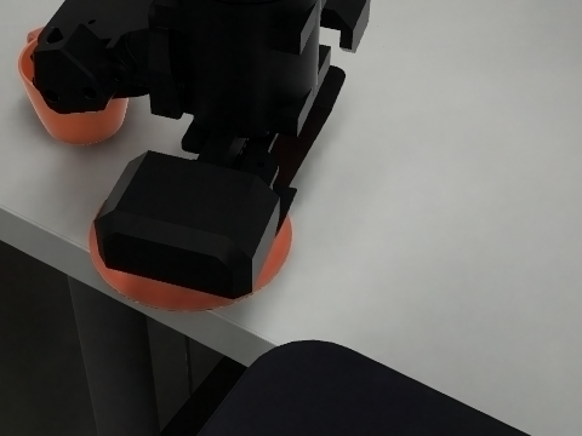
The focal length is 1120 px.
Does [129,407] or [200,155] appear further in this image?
[129,407]

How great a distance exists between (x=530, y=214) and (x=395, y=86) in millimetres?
117

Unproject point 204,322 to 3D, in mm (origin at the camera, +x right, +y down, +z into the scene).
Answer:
(-40, 49, 520)

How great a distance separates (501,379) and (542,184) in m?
0.13

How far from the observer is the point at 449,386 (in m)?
0.48

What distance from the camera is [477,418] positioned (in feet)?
1.11

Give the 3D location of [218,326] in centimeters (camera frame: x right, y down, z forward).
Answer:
(-3.3, 5.0, 51.5)

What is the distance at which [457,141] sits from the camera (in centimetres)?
59.6

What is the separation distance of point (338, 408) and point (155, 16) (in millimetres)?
169

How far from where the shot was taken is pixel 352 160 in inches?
22.99

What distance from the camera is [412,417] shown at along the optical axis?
0.34m

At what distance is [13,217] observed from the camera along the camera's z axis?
55.5 centimetres

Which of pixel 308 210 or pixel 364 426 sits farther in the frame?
pixel 308 210

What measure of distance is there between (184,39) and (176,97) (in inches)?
0.99

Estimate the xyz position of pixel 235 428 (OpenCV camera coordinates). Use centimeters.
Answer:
(-1.6, 6.3, 33.4)

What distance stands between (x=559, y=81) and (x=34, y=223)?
301 millimetres

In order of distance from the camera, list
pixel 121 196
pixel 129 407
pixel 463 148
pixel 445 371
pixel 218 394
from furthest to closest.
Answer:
pixel 218 394, pixel 129 407, pixel 463 148, pixel 445 371, pixel 121 196

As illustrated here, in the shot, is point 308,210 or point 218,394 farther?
point 218,394

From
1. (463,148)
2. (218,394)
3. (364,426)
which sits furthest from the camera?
(218,394)

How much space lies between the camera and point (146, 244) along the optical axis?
404 millimetres

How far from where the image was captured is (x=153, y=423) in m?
0.85

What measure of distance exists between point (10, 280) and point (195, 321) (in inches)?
14.74

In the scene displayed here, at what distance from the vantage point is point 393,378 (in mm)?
347
